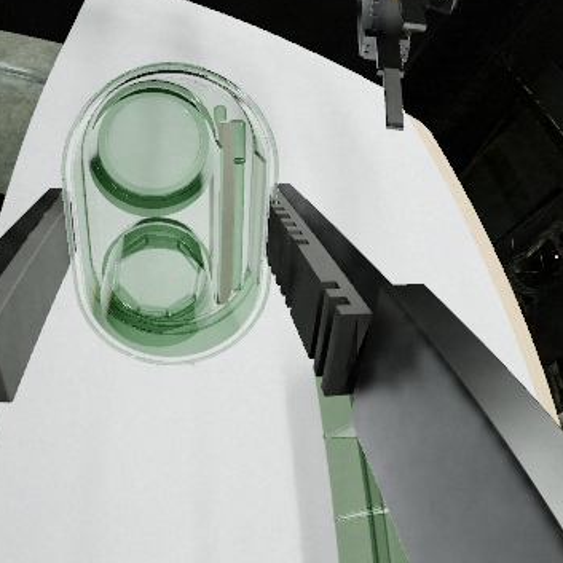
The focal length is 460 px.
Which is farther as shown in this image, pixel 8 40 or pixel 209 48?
pixel 8 40

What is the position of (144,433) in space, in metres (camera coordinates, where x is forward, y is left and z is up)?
(0.201, 0.063, -0.072)

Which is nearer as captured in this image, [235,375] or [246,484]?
[246,484]

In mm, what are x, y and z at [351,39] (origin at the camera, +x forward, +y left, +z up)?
(1397, -265, 806)

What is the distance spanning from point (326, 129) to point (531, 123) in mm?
1424

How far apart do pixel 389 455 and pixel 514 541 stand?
0.069 ft

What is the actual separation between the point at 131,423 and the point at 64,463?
1.50 inches

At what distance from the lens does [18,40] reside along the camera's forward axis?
127.3 centimetres

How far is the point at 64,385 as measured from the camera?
191 millimetres

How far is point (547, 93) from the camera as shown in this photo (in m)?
1.436

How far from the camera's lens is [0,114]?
3.452ft

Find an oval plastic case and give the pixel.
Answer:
[139,227]

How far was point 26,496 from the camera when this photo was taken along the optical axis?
154 mm

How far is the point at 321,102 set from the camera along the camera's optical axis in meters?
0.524

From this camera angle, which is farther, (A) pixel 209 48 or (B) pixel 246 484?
(A) pixel 209 48

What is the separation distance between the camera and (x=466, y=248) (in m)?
0.510

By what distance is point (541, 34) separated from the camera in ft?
4.572

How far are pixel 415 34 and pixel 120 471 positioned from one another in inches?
67.46
